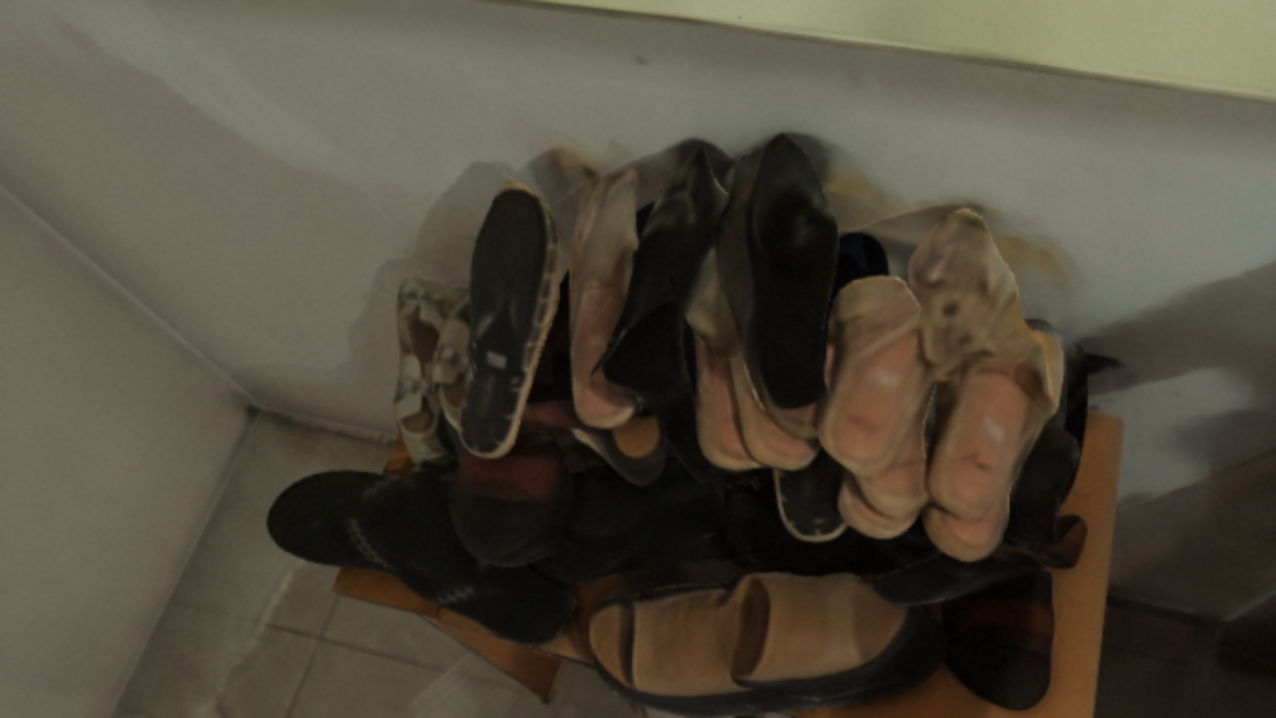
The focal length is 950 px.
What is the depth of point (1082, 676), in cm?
93.0
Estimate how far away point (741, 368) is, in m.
0.80
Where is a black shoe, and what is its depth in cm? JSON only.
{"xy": [532, 280], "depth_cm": 83.5}
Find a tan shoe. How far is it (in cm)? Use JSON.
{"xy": [823, 636], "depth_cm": 85.4}
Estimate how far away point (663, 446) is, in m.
0.86
